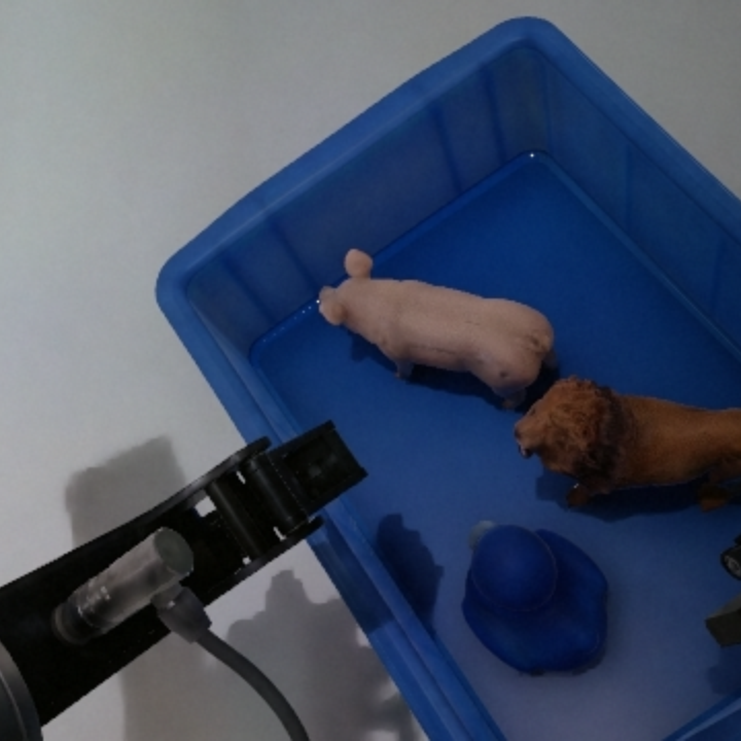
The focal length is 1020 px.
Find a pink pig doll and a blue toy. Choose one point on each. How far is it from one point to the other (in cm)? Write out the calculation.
Pink pig doll: at (441, 322), depth ≈ 37.0 cm
Blue toy: at (560, 620), depth ≈ 33.8 cm
Difference across the image ≈ 10.6 cm
Depth difference = 37.0 − 33.8 = 3.2 cm
Total distance = √(difference across the image² + depth difference²) = √(10.6² + 3.2²) = 11.1 cm
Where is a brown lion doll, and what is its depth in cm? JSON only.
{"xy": [628, 429], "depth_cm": 32.0}
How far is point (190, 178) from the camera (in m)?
0.497
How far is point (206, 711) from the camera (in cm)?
39.1
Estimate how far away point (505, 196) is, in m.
0.436
